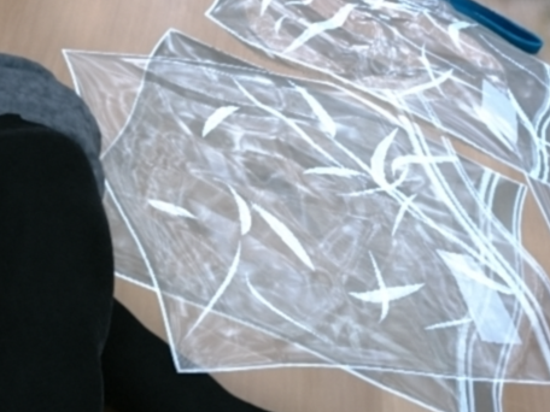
> Need depth of the surface at column 466, row 156 from the camera. In centimeters, please. Round it.
around 64 cm
> How far away does the surface at column 40, row 156 sit from the point where this was shot in centimeters? Round it.
around 44 cm
> Would you say the clear plastic bag located at column 253, row 237 is behind the surface at column 528, row 13, depth-wise, from the camera's view?
no
> i need the depth for the surface at column 129, row 402
In centimeters, please. Round it.
around 44 cm
